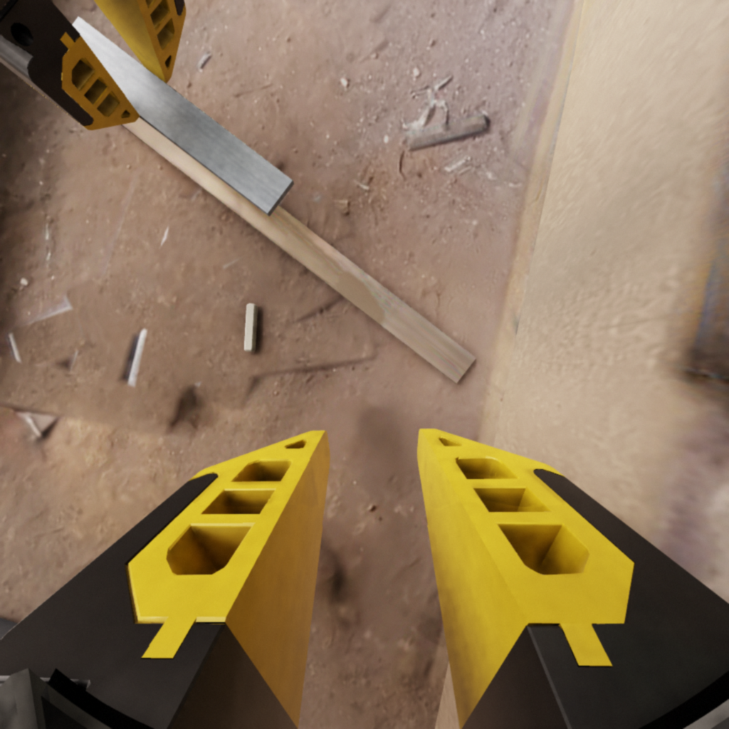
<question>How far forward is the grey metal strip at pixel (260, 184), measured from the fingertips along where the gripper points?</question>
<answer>121 millimeters ahead.</answer>
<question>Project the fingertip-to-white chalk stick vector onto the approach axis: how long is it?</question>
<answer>The white chalk stick is 118 millimeters ahead.</answer>
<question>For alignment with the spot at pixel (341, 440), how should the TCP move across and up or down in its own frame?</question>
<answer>Shift 21 millimeters left and 85 millimeters down.</answer>
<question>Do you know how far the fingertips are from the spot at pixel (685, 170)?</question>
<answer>162 millimeters in a straight line.</answer>
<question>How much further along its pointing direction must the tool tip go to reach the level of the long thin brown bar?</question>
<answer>Roughly 160 millimeters.</answer>
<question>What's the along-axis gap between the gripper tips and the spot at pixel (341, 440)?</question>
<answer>85 millimeters from the fingertips.</answer>
